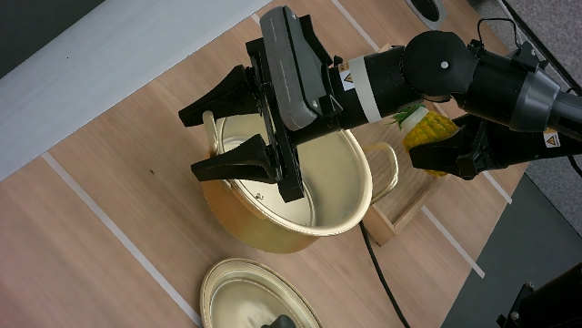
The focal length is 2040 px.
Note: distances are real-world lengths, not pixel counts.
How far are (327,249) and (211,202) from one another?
21.4cm

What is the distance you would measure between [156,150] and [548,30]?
2.597 ft

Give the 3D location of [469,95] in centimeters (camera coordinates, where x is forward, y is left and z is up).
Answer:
(177.2, -15.5, 6.0)

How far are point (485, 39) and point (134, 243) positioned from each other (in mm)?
855

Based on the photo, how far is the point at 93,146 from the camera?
1.866 m

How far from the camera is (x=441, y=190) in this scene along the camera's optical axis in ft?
7.462

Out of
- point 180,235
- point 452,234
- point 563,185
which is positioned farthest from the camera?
point 563,185

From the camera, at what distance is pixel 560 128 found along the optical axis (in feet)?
5.802

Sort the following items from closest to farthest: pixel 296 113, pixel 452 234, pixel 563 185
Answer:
pixel 296 113
pixel 452 234
pixel 563 185

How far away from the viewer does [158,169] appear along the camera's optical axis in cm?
191.8

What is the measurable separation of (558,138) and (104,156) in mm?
489

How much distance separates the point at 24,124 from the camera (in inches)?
64.34

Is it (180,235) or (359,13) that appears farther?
(359,13)

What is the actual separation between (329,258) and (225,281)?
0.180 m

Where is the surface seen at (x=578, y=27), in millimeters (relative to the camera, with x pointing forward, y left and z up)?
(2550, -360, 170)

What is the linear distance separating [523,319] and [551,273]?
51.4 cm

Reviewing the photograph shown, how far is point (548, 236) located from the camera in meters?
2.694

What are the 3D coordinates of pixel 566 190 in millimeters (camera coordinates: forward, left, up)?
(2652, -357, -35)

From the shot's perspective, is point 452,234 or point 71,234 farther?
point 452,234

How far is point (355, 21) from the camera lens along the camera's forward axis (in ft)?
7.696

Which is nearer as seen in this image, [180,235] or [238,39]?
[180,235]

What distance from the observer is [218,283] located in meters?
1.880

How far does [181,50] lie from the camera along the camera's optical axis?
4.343 ft
